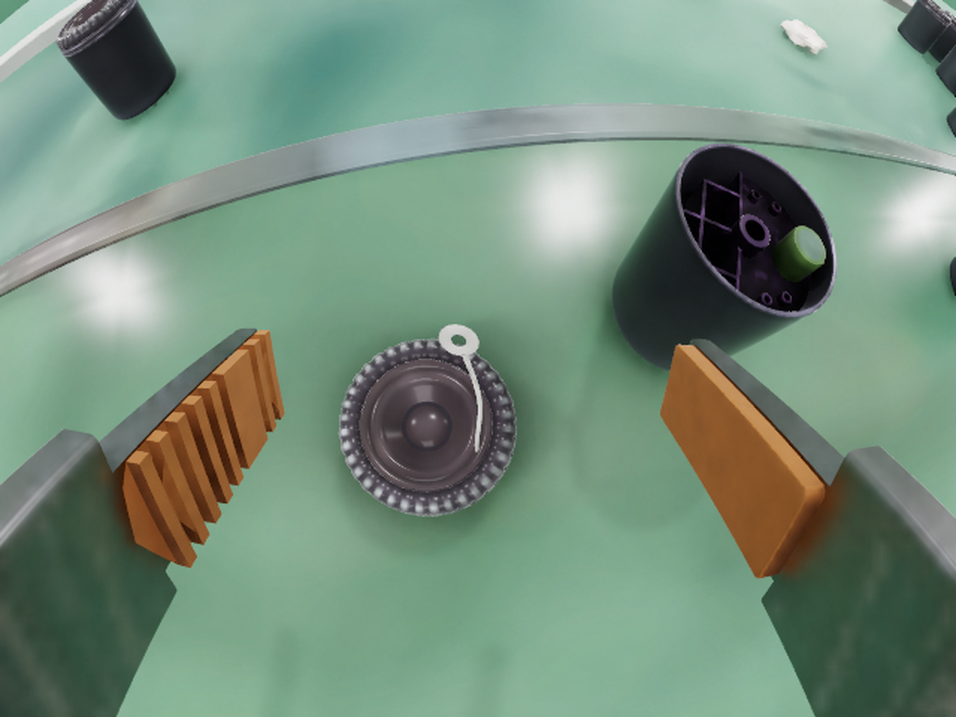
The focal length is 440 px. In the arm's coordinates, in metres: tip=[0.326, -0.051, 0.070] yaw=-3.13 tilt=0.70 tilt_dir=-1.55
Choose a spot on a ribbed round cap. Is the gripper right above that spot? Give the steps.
Ribbed round cap: at (447, 404)
Spot straight below the gripper: (472, 428)
Gap right in the image ~ -0.009 m
Gap up in the image ~ 0.009 m
Image right, in the arm's axes = (cos(yaw), sin(yaw)) = (cos(-3.13), sin(-3.13)) = (-1.000, -0.012)
Image up, in the arm's axes = (-sin(yaw), cos(yaw)) = (0.012, -1.000)
Move = gap right * image right + gap up * image up = -0.009 * (-1.000, -0.012) + 0.009 * (0.012, -1.000) = (0.009, -0.009) m
Target = tip + move = (0.326, -0.051) + (0.009, -0.009) = (0.335, -0.060) m
Length of the move = sqrt(0.009**2 + (-0.009)**2) = 0.013 m
Lined up (within 0.02 m)? 0.013 < 0.02, so yes
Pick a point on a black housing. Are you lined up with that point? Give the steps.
Black housing: at (692, 256)
Spot straight below the gripper: (472, 428)
Gap right in the image ~ 0.058 m
Gap up in the image ~ 0.040 m
Image right, in the arm's axes = (cos(yaw), sin(yaw)) = (cos(-3.13), sin(-3.13)) = (-1.000, -0.012)
Image up, in the arm's axes = (-sin(yaw), cos(yaw)) = (0.012, -1.000)
Move = gap right * image right + gap up * image up = 0.058 * (-1.000, -0.012) + 0.040 * (0.012, -1.000) = (-0.058, -0.041) m
Target = tip + move = (0.326, -0.051) + (-0.058, -0.041) = (0.268, -0.092) m
Length of the move = sqrt((-0.058)**2 + (-0.041)**2) = 0.071 m
Lined up (within 0.02 m)? 0.071 >= 0.02, so no
